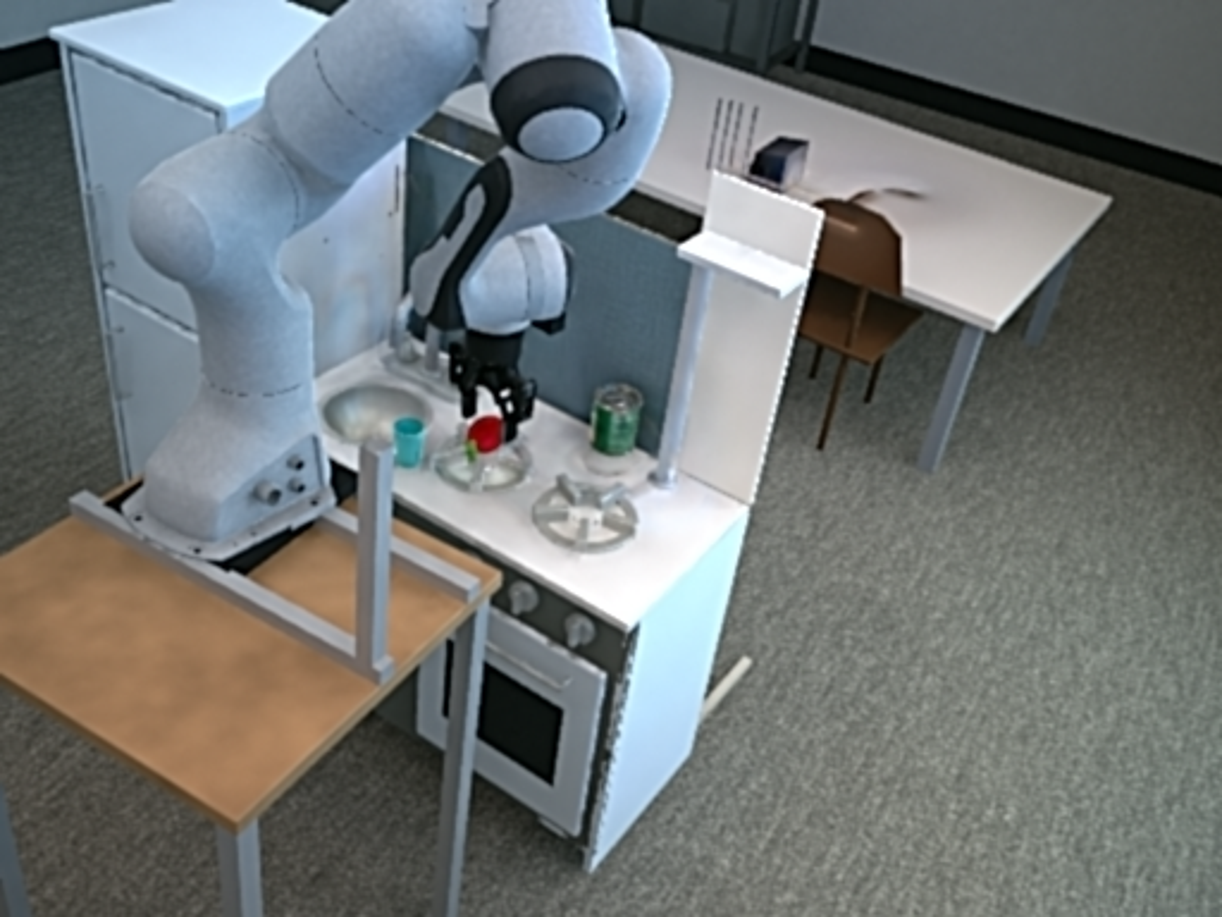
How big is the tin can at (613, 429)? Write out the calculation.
Physical span ≈ 9.7 cm
Opposite edges: (611, 455), (619, 384)
Apparent span = √((619 − 611)² + (455 − 384)²) = 71 px
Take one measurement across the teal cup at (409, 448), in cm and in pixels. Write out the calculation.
Physical span ≈ 6.3 cm
Opposite edges: (409, 418), (409, 467)
Apparent span = 467 − 418 = 49 px
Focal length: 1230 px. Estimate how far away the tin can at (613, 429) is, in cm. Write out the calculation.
Depth = focal length × physical span ÷ apparent span = 1230 × 9.7 ÷ 71 = 168.0 cm
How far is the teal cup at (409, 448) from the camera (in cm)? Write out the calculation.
Depth = focal length × physical span ÷ apparent span = 1230 × 6.3 ÷ 49 = 158.1 cm
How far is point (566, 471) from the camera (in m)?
1.622
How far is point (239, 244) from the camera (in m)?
1.067
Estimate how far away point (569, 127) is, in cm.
95.1
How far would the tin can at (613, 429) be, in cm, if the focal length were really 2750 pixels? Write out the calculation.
Depth = focal length × physical span ÷ apparent span = 2750 × 9.7 ÷ 71 = 375.7 cm
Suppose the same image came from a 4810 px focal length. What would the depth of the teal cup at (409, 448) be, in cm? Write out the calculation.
Depth = focal length × physical span ÷ apparent span = 4810 × 6.3 ÷ 49 = 618.4 cm
